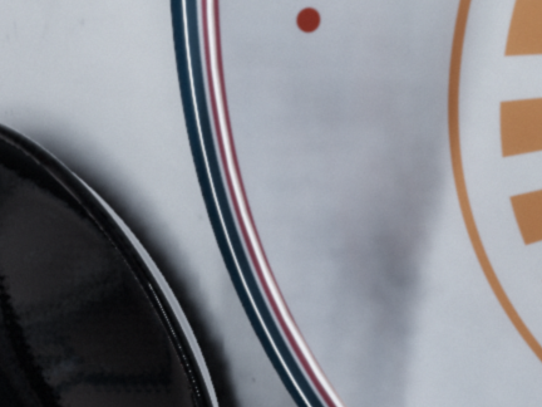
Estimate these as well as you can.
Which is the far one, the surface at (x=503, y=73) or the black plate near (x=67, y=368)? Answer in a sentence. The black plate near (x=67, y=368) is the more distant one.
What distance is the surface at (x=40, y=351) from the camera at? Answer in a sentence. I'd say 6 in.
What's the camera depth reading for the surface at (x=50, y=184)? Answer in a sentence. I'd say 5 in.
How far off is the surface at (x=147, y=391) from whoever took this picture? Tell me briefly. Somewhere near 5 in.
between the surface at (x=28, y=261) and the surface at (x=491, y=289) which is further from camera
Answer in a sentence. I'd go with the surface at (x=28, y=261).
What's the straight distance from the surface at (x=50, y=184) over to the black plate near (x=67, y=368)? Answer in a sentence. I get 3 in.
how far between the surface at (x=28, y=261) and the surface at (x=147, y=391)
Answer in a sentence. I'd say 2 in.
